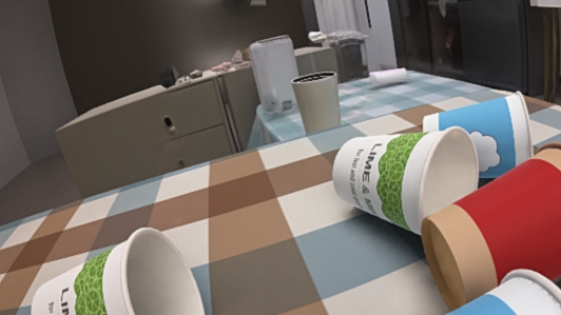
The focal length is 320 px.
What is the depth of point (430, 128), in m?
0.235
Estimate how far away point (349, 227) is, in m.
0.222
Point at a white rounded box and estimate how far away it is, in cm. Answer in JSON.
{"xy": [279, 92], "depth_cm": 86.1}
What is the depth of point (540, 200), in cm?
11.2
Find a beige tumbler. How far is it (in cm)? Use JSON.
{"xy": [309, 87], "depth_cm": 51.5}
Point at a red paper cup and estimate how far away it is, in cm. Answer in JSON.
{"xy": [513, 222], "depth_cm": 11.2}
